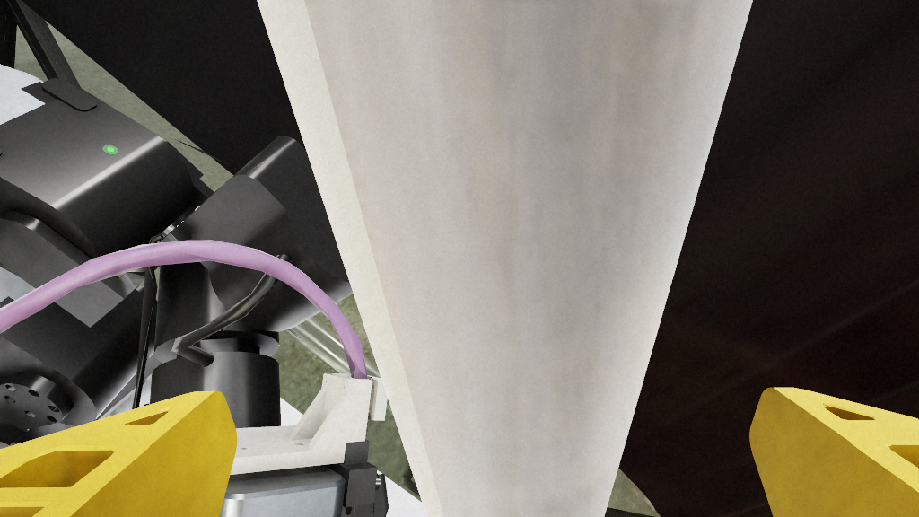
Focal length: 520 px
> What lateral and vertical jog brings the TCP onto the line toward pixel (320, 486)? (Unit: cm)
left: 5; down: 8
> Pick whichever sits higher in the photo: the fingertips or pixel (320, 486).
the fingertips
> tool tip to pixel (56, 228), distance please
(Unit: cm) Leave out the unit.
21
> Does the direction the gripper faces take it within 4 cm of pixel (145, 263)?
no
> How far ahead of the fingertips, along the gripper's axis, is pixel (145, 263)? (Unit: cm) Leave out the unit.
6
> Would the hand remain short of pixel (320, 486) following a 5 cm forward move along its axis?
no
